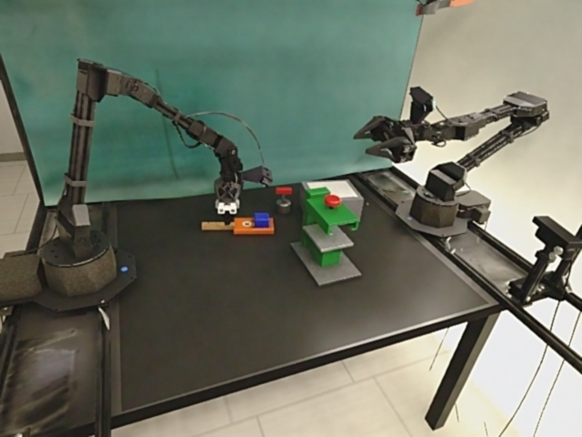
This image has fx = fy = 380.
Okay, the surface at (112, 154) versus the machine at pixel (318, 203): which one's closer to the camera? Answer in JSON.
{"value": "machine at pixel (318, 203)"}
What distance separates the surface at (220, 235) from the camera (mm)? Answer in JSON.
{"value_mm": 1052}
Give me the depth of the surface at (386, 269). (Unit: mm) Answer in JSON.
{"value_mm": 976}
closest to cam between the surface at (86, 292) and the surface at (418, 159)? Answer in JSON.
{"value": "surface at (86, 292)"}
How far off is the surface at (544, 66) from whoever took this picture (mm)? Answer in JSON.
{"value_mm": 1127}
